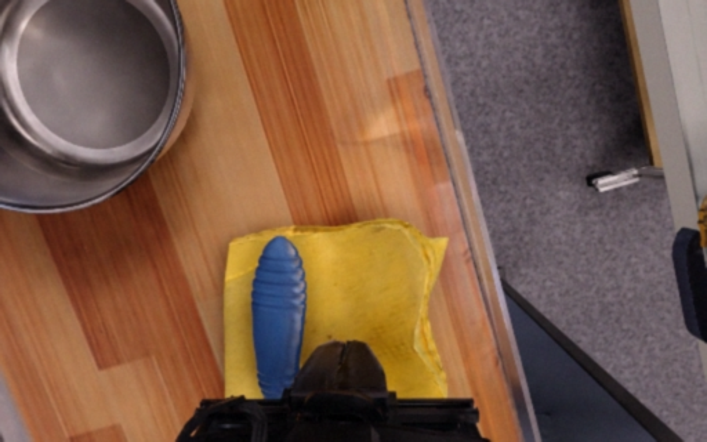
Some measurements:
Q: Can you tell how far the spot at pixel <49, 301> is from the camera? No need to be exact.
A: Roughly 23 cm
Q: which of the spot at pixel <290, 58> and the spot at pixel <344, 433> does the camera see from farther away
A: The spot at pixel <290, 58>
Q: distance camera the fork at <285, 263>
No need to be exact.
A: Roughly 20 cm
